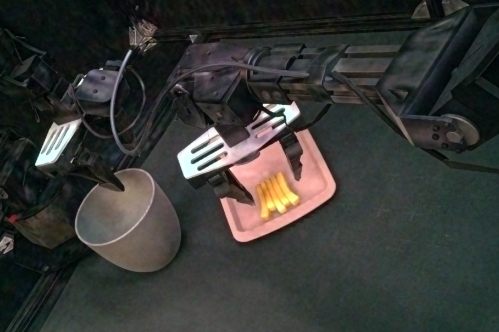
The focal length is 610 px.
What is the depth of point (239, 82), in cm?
51.1
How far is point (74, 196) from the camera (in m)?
0.91
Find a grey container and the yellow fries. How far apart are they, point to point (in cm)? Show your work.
Grey container: at (145, 235), depth ~ 75.9 cm
Yellow fries: at (269, 197), depth ~ 79.7 cm
Difference in the image plane ~ 16.6 cm
Depth difference = 79.7 - 75.9 = 3.8 cm
Total distance = sqrt(difference in the image plane**2 + depth difference**2) = sqrt(16.6**2 + 3.8**2) = 17.0 cm
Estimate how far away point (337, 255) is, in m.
0.71
